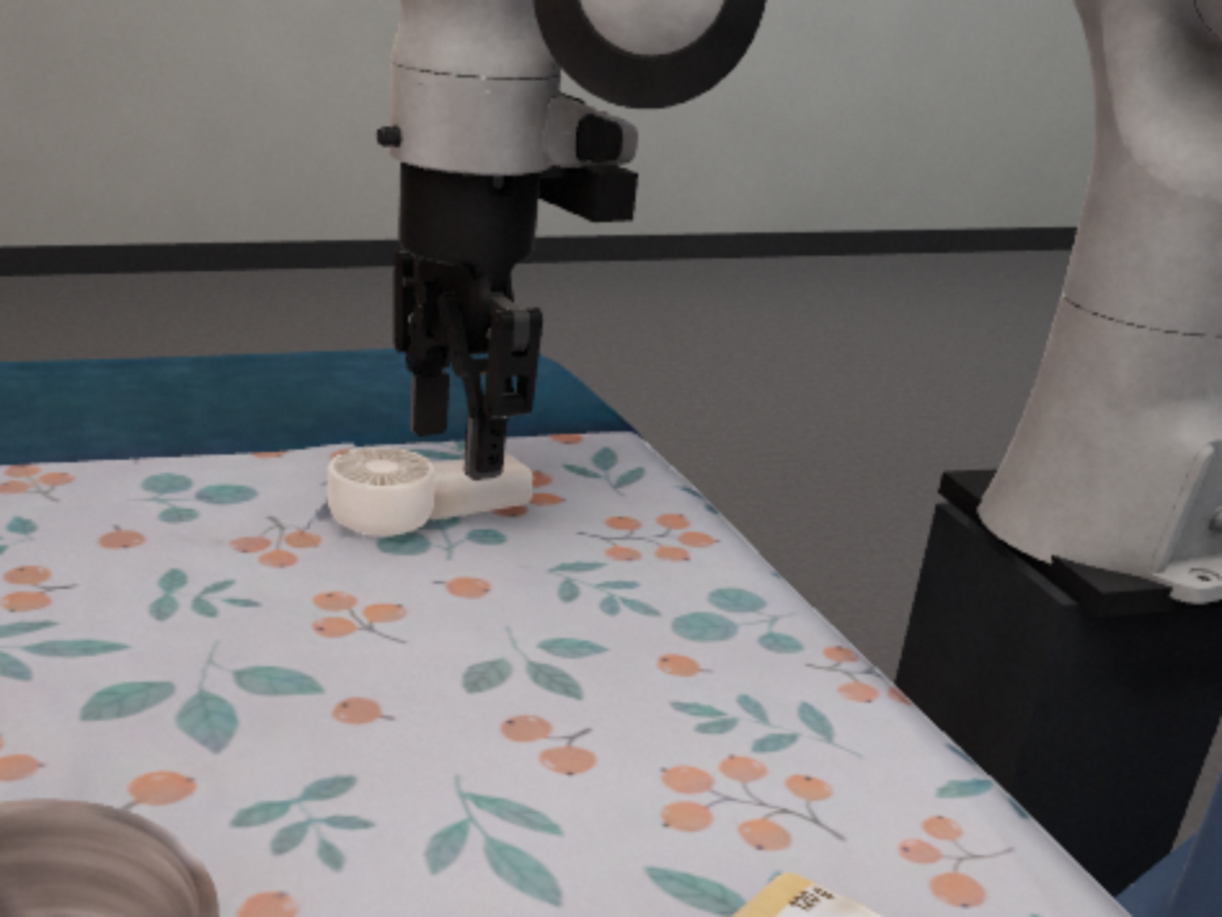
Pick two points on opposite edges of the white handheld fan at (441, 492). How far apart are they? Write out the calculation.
Physical span ≈ 12.7 cm
Edge pixels: (328, 492), (532, 492)
Apparent span = 532 - 328 = 204 px
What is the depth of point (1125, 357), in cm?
73.9
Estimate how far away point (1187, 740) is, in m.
0.846
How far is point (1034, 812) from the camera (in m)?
0.843
